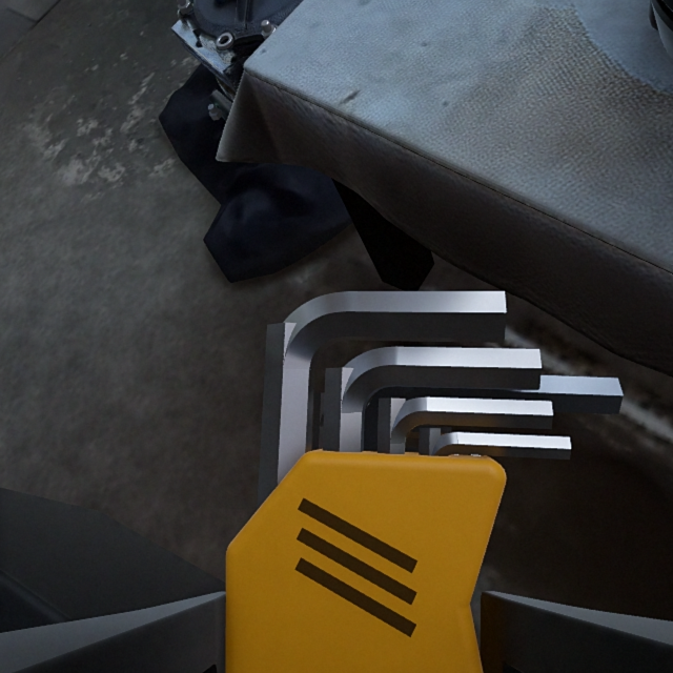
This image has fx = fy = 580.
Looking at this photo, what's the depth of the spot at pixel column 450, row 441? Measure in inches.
Looks like 4.1 inches.
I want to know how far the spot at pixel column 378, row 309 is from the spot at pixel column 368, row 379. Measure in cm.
Roughly 1.3 centimeters in a straight line.
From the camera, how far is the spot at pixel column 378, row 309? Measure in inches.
Maybe 4.2 inches.
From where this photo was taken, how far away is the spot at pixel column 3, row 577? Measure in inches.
The camera is 8.7 inches from the spot at pixel column 3, row 577.
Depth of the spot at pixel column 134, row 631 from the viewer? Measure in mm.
Roughly 62 millimeters from the viewpoint.
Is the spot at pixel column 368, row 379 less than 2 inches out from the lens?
No.
